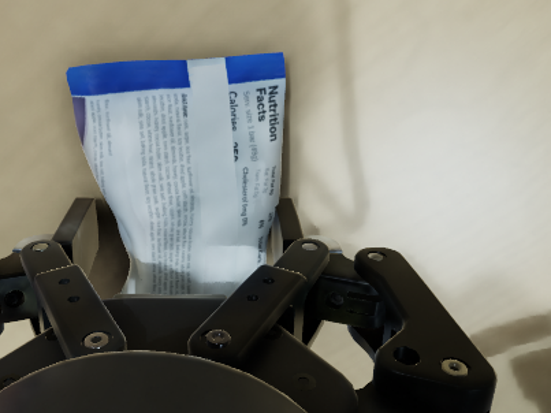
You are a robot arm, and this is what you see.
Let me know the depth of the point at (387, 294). 14.7 centimetres
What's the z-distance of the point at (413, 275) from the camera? 15.4 centimetres
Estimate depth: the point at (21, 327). 22.6 centimetres
